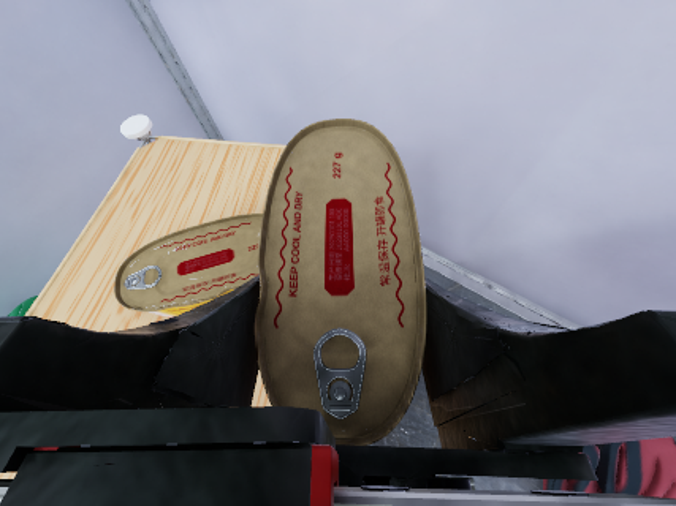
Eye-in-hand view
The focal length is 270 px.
Along the optical axis, what's the offset from the oval canned food at pixel x=325, y=288 to the spot at x=330, y=11 in centimetres? Use a full sentence.

Along the optical axis, the spot at x=330, y=11 is offset behind the oval canned food at pixel x=325, y=288 by 21.2 centimeters.

Estimate the true distance between the oval canned food at pixel x=325, y=288 and the spot at x=627, y=302. Answer in centimetres. Use a full sentence.

The distance of the oval canned food at pixel x=325, y=288 from the spot at x=627, y=302 is about 53.9 centimeters.

Which sits closer to the camera, the spot at x=412, y=230 or the spot at x=331, y=105, in this frame? Use a full sentence.

Depth-wise, of the spot at x=412, y=230 and the spot at x=331, y=105, the nearer is the spot at x=412, y=230.

Range to the spot at x=238, y=177 in centimetres? Use a full sentence.

The estimated depth of the spot at x=238, y=177 from the camera is 31.6 centimeters.

From the camera's point of view, which is nearer: the spot at x=627, y=302 or the spot at x=488, y=454? Use a full sentence.

Comparing the spot at x=627, y=302 and the spot at x=488, y=454, the smaller distance from the camera belongs to the spot at x=488, y=454.

Check whether the distance from the camera to the spot at x=656, y=453 exceeds 71 centimeters.

No

If you measured straight from the spot at x=656, y=453 to the spot at x=330, y=11 with a ruler, what would you get in centimetres? Use a full sentence.

The vector from the spot at x=656, y=453 to the spot at x=330, y=11 has a length of 75.1 centimeters.

